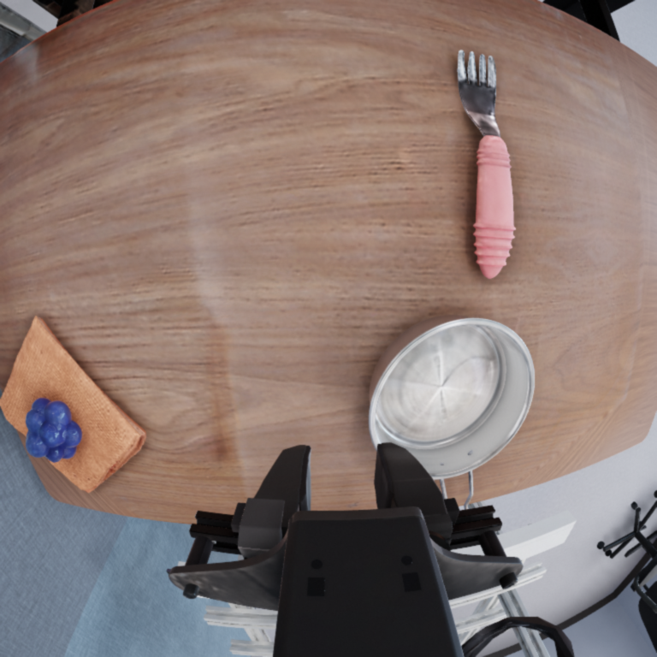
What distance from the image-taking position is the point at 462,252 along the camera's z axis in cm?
16.8

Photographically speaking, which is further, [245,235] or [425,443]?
[425,443]

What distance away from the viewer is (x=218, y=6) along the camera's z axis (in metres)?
0.117

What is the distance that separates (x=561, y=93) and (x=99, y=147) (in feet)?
0.950

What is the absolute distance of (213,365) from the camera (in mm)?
177

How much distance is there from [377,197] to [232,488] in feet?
0.674

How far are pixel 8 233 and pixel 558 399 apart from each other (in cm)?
41.2

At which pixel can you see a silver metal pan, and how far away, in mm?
(466, 379), 189 mm

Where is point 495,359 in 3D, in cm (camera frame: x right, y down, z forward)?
(10.4, 1.9, 18.7)

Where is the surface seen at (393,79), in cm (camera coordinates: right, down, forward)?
(3.4, -13.2, 13.9)

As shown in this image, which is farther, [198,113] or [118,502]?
[118,502]

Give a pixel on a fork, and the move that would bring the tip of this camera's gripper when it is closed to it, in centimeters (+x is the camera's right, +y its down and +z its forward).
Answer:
(488, 246), offset (7.7, -9.9, 2.3)

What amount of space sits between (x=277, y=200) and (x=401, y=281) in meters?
0.077

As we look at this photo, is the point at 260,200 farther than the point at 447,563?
Yes

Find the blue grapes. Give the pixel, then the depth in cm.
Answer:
(54, 430), 15.2 cm

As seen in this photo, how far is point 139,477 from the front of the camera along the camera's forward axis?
7.83 inches

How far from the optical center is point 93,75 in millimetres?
121

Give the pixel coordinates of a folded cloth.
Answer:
(107, 421)

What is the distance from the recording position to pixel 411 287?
6.76 inches

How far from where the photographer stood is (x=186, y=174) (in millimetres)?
147

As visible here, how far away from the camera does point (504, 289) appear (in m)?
0.175
